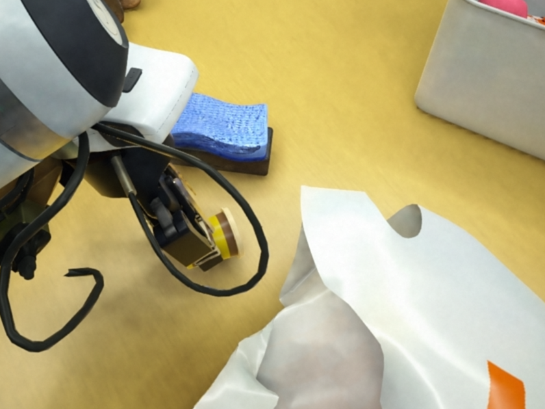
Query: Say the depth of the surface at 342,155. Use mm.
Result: 661
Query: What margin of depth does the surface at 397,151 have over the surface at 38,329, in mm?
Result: 182
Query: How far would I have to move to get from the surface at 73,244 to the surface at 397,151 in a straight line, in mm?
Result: 382
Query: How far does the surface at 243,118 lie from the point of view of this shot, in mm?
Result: 603
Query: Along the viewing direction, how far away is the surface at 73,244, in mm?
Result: 548
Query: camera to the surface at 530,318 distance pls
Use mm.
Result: 394
